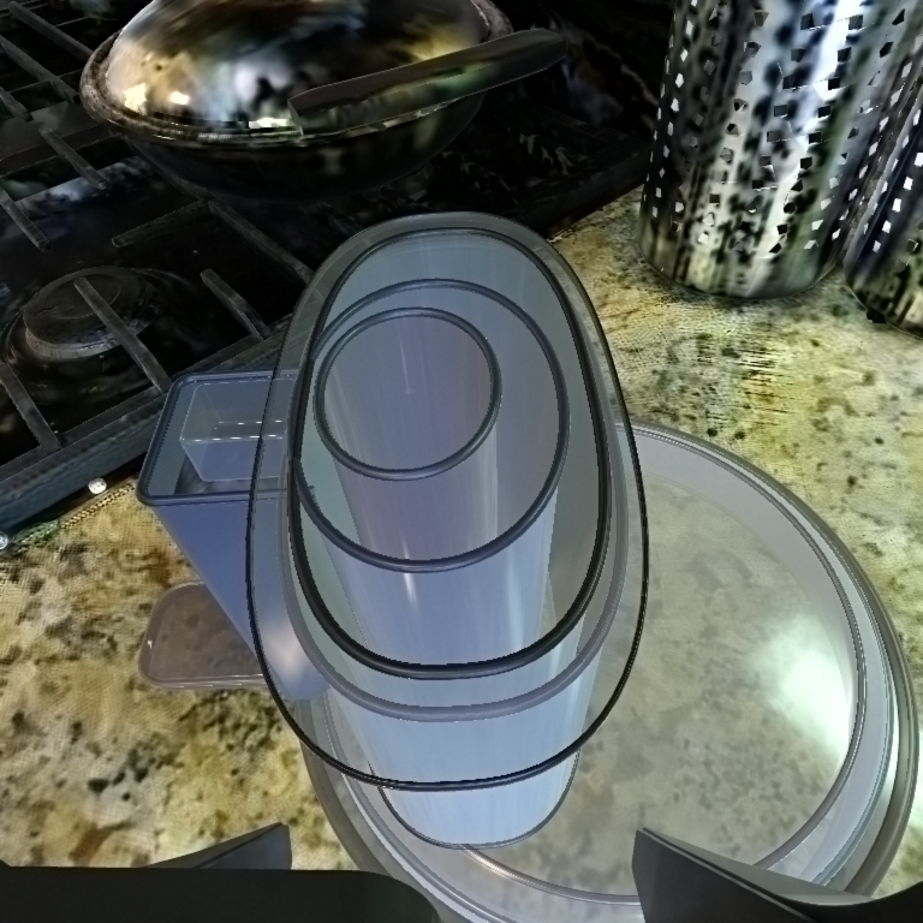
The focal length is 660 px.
Which way must you shift to be aligned with the pan located at [374, 101]: left or right?
Answer: Left
How far do I need to slide sideways to line up with the steel utensil holder located at [724, 243]?
Answer: 14.0 cm to the right
What distance separates the pan located at [374, 101] from the camera?
Answer: 28.7 cm
lateral delta fingertips to the stove grate located at [135, 429]
Answer: 15.9 cm to the left
Which lies nearer to the arm's fingertips, the point at [286, 126] or the point at [415, 91]?
Answer: The point at [415, 91]
